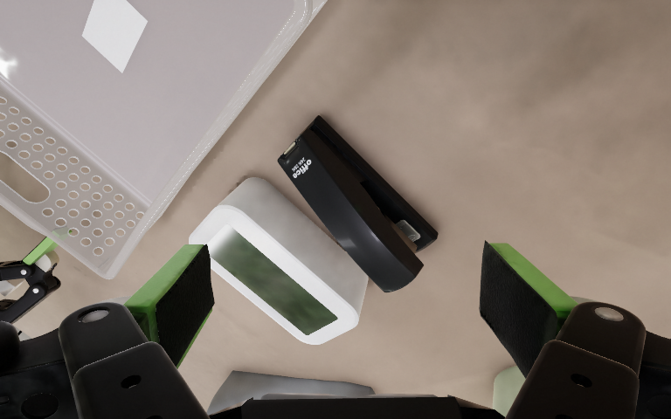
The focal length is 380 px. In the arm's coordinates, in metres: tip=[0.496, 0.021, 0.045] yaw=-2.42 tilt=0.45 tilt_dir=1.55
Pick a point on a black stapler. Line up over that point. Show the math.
Black stapler: at (353, 212)
Where the gripper would land: (406, 116)
Error right in the picture ≈ -0.019 m
Error up in the picture ≈ -0.044 m
Picture right, in the arm's axes = (cos(yaw), sin(yaw)) = (cos(-2.42), sin(-2.42)) = (-0.751, -0.661)
Picture up, in the arm's axes = (-sin(yaw), cos(yaw)) = (0.661, -0.751)
Move = error right × picture right + error up × picture up = -0.019 × (-0.751, -0.661) + (-0.044) × (0.661, -0.751) = (-0.015, 0.046) m
Target = tip + move = (0.496, 0.021) + (-0.015, 0.046) = (0.481, 0.067) m
Distance to move = √((-0.015)² + 0.046²) = 0.048 m
Lined up before the move (within 0.02 m)? 0.048 ≥ 0.02, so no
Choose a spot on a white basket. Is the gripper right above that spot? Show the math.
White basket: at (169, 114)
Where the gripper would land: (406, 116)
Error right in the picture ≈ -0.176 m
Error up in the picture ≈ -0.020 m
Picture right, in the arm's axes = (cos(yaw), sin(yaw)) = (cos(-2.42), sin(-2.42)) = (-0.751, -0.661)
Picture up, in the arm's axes = (-sin(yaw), cos(yaw)) = (0.661, -0.751)
Move = error right × picture right + error up × picture up = -0.176 × (-0.751, -0.661) + (-0.020) × (0.661, -0.751) = (0.119, 0.131) m
Target = tip + move = (0.496, 0.021) + (0.119, 0.131) = (0.615, 0.152) m
Distance to move = √(0.119² + 0.131²) = 0.177 m
Lined up (within 0.02 m)? 0.177 ≥ 0.02, so no
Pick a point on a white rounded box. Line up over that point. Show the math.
White rounded box: at (269, 241)
Where the gripper would land: (406, 116)
Error right in the picture ≈ -0.079 m
Error up in the picture ≈ -0.084 m
Picture right, in the arm's axes = (cos(yaw), sin(yaw)) = (cos(-2.42), sin(-2.42)) = (-0.751, -0.661)
Picture up, in the arm's axes = (-sin(yaw), cos(yaw)) = (0.661, -0.751)
Move = error right × picture right + error up × picture up = -0.079 × (-0.751, -0.661) + (-0.084) × (0.661, -0.751) = (0.004, 0.115) m
Target = tip + move = (0.496, 0.021) + (0.004, 0.115) = (0.500, 0.136) m
Distance to move = √(0.004² + 0.115²) = 0.115 m
Lined up before the move (within 0.02 m)? 0.115 ≥ 0.02, so no
